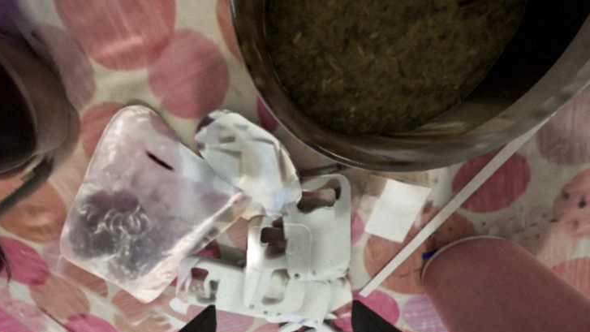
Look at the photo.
Lateral shift needed to align the end effector with the blank bottle opener seen at [317, 249]? Reply in plain English.
I'd say 27 mm right.
I need to point straight at point [117, 121]. How much left/right, how much up/down? Reply in plain English.
108 mm left and 97 mm up, then it's aligned.
need to line the fingers up with point [425, 192], which way, left or right? Reply in plain English.
Right, as far as I can tell.
